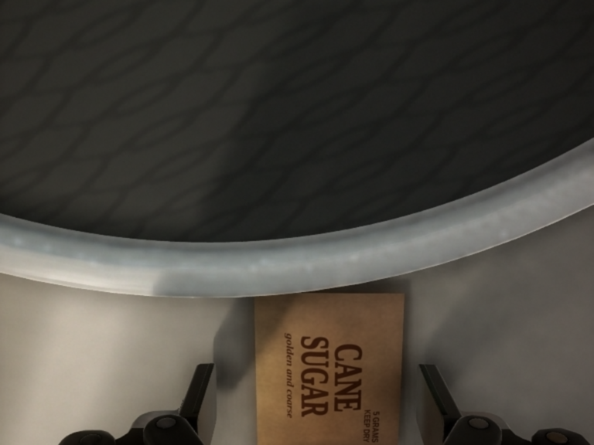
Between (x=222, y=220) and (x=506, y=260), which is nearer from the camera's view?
(x=222, y=220)

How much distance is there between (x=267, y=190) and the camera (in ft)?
0.557

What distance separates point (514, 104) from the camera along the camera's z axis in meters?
0.163

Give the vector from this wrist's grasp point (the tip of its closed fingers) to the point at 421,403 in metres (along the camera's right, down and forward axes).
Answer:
(0.034, 0.003, -0.016)

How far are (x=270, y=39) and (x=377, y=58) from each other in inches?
1.17

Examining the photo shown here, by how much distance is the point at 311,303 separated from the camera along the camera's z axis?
0.649 ft

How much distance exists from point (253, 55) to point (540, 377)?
0.482 ft

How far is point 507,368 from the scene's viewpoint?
0.207 meters

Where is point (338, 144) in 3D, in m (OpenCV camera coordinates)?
(0.012, -0.022, 0.167)

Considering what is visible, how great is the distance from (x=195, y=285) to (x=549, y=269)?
11.8 cm

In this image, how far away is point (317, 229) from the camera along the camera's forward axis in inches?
6.79

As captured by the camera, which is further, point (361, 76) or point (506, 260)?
point (506, 260)

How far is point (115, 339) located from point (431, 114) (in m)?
0.130

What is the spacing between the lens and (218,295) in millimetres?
167

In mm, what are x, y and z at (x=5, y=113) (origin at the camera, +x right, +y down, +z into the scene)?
(-82, -30, 165)

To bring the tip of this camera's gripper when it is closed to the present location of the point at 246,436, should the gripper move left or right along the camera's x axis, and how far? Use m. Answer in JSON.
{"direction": "left", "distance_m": 0.025}

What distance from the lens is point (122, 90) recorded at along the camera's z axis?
163 millimetres

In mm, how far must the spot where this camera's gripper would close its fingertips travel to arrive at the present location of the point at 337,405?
12

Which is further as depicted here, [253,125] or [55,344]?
[55,344]

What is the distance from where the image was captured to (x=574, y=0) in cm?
15.7

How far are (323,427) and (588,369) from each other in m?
0.095

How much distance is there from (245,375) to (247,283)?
0.056m

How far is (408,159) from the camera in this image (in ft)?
0.549

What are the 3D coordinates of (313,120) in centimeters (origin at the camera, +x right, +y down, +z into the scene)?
(0.5, -2.8, 16.5)

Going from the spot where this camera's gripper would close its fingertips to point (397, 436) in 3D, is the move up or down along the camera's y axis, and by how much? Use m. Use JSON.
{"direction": "down", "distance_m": 0.020}
